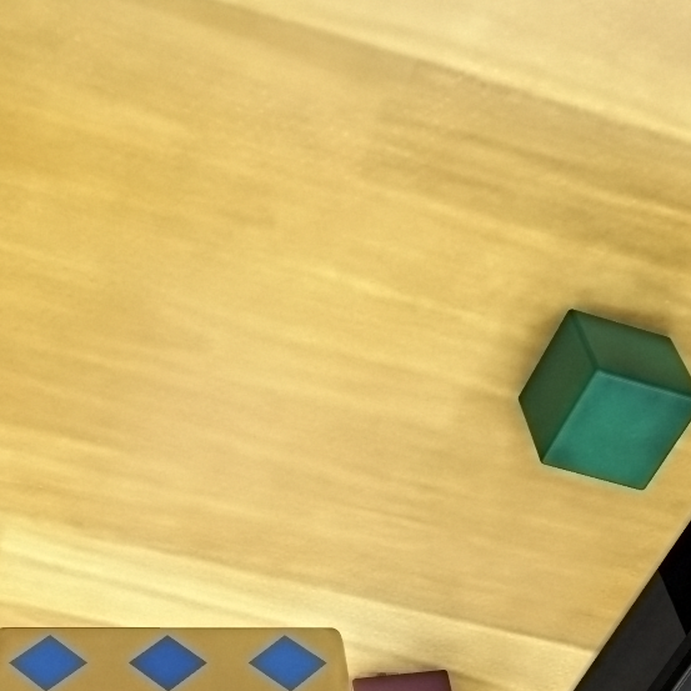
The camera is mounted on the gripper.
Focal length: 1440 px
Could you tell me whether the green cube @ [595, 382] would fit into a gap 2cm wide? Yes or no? no
